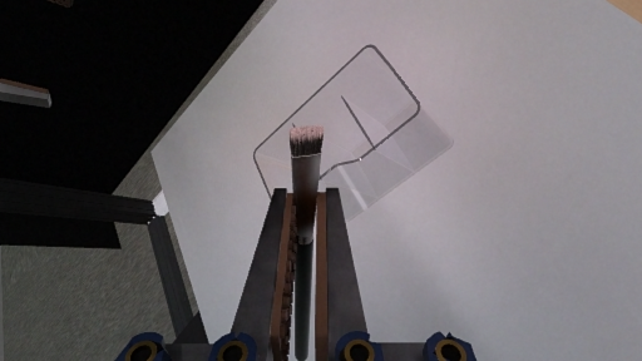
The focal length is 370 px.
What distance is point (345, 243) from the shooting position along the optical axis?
0.343 feet

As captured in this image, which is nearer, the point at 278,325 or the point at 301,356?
the point at 278,325

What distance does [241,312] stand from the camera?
0.285 feet

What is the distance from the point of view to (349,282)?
0.307 feet

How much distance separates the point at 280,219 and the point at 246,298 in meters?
0.03

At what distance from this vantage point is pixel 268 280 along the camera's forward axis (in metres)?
0.09

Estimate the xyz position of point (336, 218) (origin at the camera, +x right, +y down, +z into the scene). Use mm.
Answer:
(5, 12, 113)

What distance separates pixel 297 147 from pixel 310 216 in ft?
0.09

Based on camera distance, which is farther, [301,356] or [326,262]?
[301,356]

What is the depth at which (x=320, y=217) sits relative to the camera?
0.377 feet

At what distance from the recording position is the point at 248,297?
9.0 centimetres

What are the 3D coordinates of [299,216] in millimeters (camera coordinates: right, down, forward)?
(-8, 12, 126)

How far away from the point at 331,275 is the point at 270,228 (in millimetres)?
25

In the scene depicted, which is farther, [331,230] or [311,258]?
[311,258]

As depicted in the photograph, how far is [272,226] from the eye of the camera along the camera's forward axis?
4.36 inches

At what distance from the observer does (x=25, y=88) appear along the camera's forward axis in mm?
251

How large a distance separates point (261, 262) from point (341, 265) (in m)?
0.02
